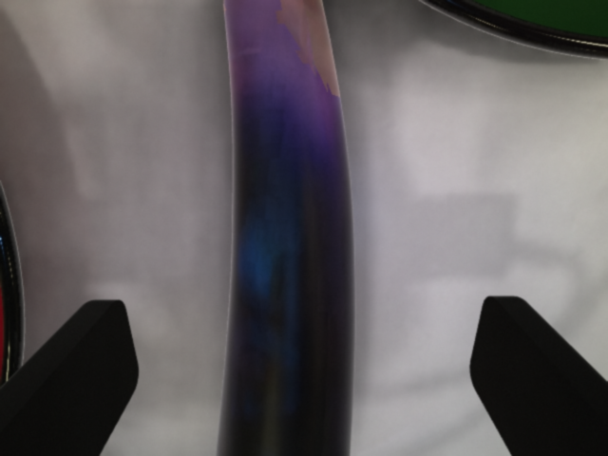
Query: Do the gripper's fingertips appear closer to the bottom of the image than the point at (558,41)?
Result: yes
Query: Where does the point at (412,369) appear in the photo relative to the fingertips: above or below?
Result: below
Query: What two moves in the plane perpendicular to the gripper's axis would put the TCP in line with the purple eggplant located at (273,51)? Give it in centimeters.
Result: 0.7 cm left, 5.5 cm up
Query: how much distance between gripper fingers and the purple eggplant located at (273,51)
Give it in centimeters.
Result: around 6.0 cm
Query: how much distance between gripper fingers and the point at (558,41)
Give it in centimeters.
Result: around 8.0 cm
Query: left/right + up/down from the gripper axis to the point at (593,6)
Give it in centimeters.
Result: 6.8 cm right, 6.5 cm up
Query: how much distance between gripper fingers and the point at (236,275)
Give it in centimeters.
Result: around 2.3 cm
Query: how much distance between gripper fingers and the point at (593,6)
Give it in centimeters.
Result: around 9.9 cm
